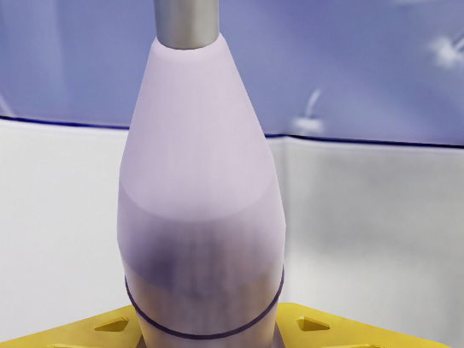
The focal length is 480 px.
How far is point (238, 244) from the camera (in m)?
0.05
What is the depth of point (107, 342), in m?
0.07
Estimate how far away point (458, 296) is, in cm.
16.1
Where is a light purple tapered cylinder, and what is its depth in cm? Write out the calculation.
Location: (196, 339)
Opposite edges: (117, 215), (278, 186)
Size in pixels = sqrt((278 - 117)^2 + (215 - 186)^2) = 164 px
True size ≈ 1.8 cm
Distance from the camera = focal length * true size / size in pixels = 480 * 1.8 / 164 = 5.3 cm
